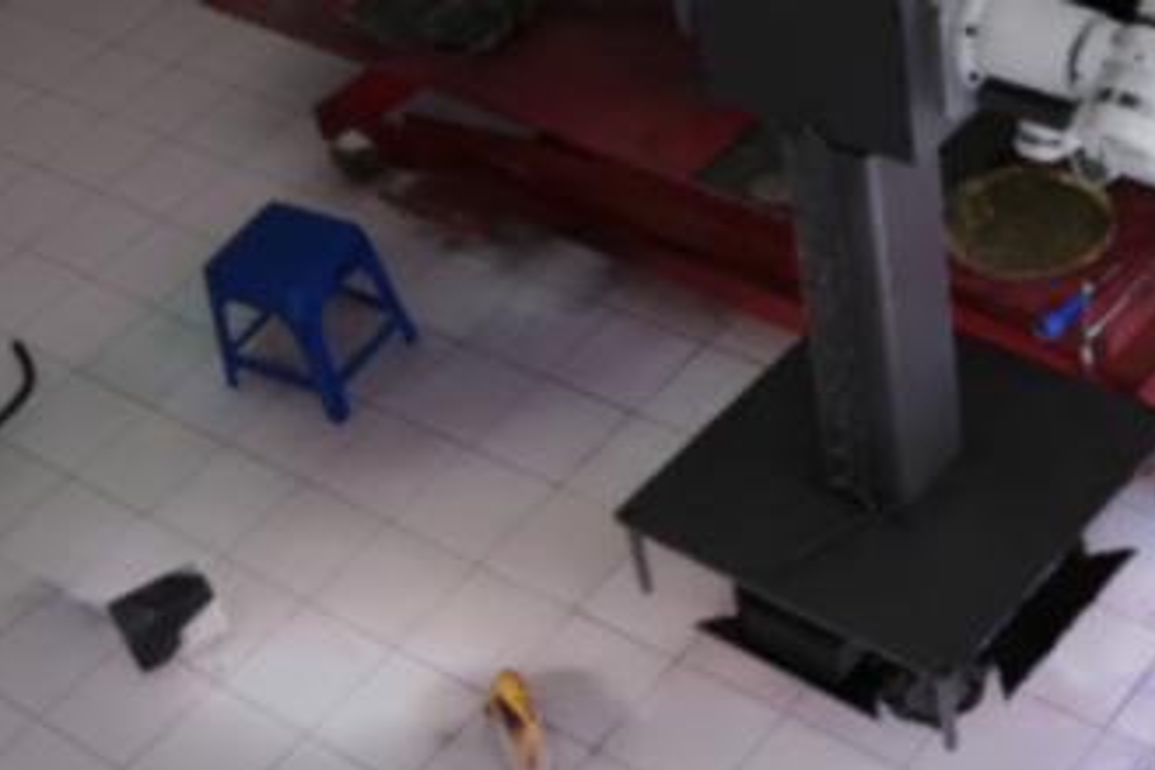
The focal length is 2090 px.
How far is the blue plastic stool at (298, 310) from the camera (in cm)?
352.5
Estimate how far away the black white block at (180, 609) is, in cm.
312.5
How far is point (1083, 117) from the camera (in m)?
2.185
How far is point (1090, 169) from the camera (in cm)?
268.1
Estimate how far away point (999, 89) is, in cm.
226.8
